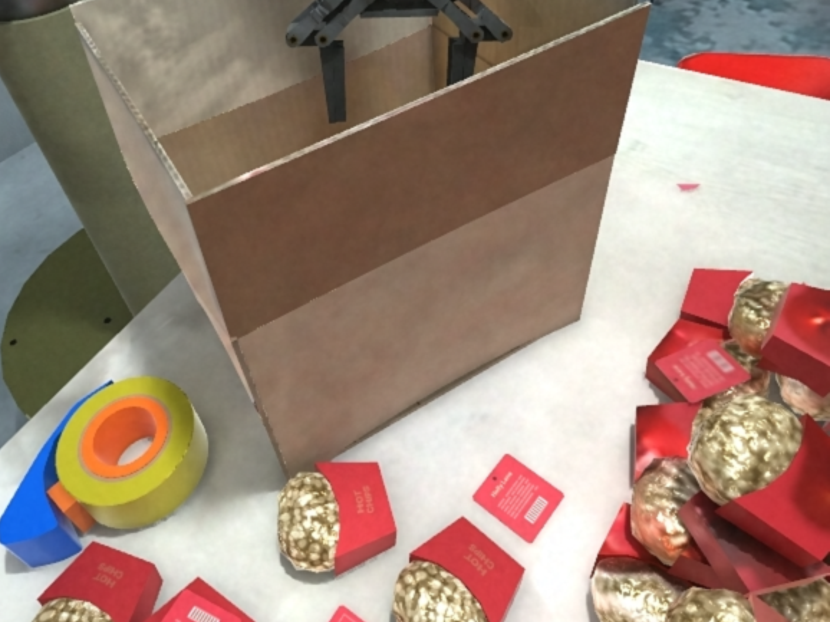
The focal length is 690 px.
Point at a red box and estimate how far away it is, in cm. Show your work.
Position in the image: (748, 466)
Endpoints: (739, 526), (809, 416)
Span in pixels = sqrt((809 - 739)**2 + (526 - 416)**2) = 130 px
True span ~ 7.9 cm
Distance = focal length * true span / span in pixels = 690 * 7.9 / 130 = 41.9 cm
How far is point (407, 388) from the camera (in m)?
0.589
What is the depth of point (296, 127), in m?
0.662
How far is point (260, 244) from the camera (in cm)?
38.5
